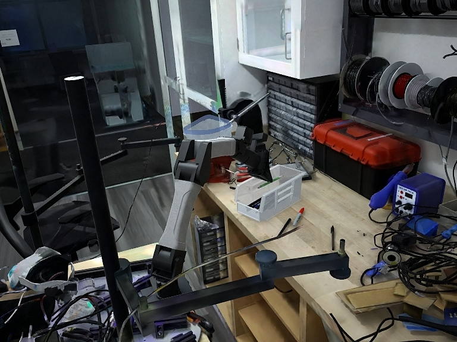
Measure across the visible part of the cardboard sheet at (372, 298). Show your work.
Actual span: about 12.5 cm
Edge pixels: (349, 302), (395, 295)
Apparent span = sqrt((395 - 349)^2 + (302 - 295)^2) = 47 px
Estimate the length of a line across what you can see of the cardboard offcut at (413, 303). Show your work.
Actual span: about 6.8 cm
Edge pixels: (402, 299), (428, 309)
Apparent span = sqrt((428 - 402)^2 + (309 - 299)^2) = 28 px
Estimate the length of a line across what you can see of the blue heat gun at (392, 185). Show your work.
Actual span: about 23.5 cm
Edge pixels: (371, 208), (413, 165)
Apparent span = sqrt((413 - 371)^2 + (208 - 165)^2) = 60 px
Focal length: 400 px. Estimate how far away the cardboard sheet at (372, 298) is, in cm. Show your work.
Depth = focal length * actual span / apparent span = 400 * 12.5 / 47 = 106.4 cm
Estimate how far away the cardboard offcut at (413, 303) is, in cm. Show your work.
Depth = focal length * actual span / apparent span = 400 * 6.8 / 28 = 97.1 cm
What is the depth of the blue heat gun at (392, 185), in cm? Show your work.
Depth = focal length * actual span / apparent span = 400 * 23.5 / 60 = 156.7 cm
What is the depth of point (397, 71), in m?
1.466
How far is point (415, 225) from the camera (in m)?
1.368
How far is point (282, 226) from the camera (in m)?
1.471
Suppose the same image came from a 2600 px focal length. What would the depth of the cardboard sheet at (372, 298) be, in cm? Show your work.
Depth = focal length * actual span / apparent span = 2600 * 12.5 / 47 = 691.5 cm
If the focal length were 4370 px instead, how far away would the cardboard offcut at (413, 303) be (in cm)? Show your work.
Depth = focal length * actual span / apparent span = 4370 * 6.8 / 28 = 1061.3 cm
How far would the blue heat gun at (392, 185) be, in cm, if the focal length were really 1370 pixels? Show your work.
Depth = focal length * actual span / apparent span = 1370 * 23.5 / 60 = 536.6 cm
